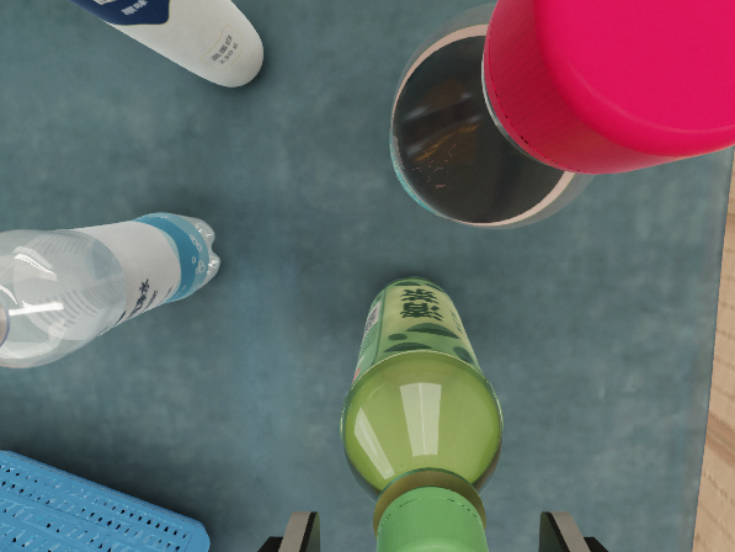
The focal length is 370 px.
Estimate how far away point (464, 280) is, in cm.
28.6
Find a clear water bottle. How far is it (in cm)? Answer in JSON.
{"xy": [68, 267], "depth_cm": 15.5}
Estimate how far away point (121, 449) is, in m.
0.303
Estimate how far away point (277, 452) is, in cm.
30.4
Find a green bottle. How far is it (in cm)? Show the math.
Pixel: (409, 389)
Edges: (342, 410), (498, 401)
Size in the image = sqrt((498 - 342)**2 + (410 - 401)**2) = 156 px
Actual size ~ 6.1 cm
Depth = focal length * actual size / size in the image = 370 * 6.1 / 156 = 14.5 cm
